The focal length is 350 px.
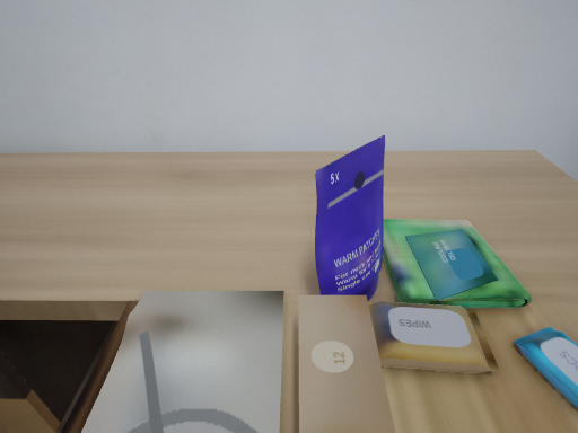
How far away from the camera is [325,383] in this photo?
26.6 cm

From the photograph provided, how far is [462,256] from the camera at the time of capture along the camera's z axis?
1.452 feet

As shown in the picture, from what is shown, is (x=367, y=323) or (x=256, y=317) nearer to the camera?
(x=367, y=323)

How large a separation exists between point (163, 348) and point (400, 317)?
0.838 feet

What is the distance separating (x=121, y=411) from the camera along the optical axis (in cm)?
32.3

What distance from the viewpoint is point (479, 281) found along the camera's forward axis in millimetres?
409

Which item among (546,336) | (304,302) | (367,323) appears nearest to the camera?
(367,323)

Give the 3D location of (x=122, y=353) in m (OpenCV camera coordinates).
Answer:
(-0.178, 0.147, 0.373)

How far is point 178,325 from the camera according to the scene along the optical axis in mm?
394

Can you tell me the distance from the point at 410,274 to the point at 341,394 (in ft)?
0.687

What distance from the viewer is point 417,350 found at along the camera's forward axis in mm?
339

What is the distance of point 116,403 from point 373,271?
0.988 ft

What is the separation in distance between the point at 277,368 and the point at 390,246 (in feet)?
0.720

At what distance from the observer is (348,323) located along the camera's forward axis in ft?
1.021

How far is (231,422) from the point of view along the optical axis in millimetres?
313

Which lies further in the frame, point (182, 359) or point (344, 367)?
point (182, 359)

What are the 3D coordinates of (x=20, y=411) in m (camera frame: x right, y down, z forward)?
(-0.478, 0.347, 0.621)
